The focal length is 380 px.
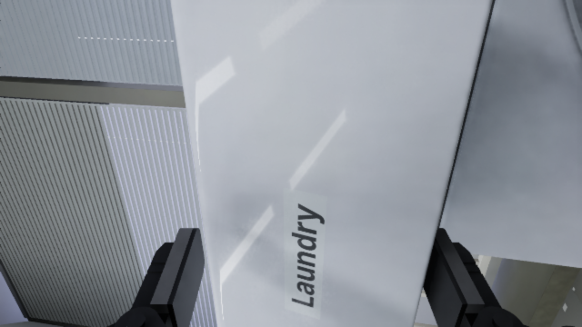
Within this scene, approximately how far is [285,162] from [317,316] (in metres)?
0.074

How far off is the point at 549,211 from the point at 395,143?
0.209 meters

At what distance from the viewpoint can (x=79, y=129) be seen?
166.4 centimetres

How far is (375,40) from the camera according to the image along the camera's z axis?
10.2cm

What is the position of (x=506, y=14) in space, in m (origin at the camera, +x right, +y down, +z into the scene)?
(0.118, -0.081, 0.208)

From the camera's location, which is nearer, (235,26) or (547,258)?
(235,26)

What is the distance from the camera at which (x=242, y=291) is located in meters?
0.173

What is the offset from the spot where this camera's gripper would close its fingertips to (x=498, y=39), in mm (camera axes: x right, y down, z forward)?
(110, -99, 60)

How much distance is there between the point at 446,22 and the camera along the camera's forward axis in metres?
0.094

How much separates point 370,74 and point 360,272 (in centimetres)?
7.5

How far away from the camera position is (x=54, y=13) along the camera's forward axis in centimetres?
142.3

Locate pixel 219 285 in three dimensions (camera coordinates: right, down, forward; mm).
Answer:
(-33, 57, 178)

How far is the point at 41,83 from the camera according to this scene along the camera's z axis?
1588 millimetres

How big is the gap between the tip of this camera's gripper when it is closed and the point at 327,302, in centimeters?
3.0

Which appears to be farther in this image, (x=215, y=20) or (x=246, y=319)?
(x=246, y=319)

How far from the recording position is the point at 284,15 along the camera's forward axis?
0.108 meters

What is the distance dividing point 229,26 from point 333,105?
0.040 m

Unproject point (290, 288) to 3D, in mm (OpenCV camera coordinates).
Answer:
(0, 53, 160)

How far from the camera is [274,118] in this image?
12.5 centimetres

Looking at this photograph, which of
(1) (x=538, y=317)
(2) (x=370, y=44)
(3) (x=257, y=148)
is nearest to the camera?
(2) (x=370, y=44)

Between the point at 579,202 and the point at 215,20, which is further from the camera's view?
the point at 579,202

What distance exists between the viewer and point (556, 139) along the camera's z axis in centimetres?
23.5

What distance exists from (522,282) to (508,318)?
1714mm

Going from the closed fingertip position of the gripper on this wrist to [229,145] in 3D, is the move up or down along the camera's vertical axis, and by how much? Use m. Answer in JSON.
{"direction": "up", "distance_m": 0.035}

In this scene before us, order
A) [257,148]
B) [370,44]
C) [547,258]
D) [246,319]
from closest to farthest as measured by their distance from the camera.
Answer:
[370,44] < [257,148] < [246,319] < [547,258]

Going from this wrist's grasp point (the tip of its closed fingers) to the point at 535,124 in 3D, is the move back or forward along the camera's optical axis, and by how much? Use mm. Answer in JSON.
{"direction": "forward", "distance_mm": 79}

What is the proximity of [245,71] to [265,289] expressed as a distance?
9.7 cm
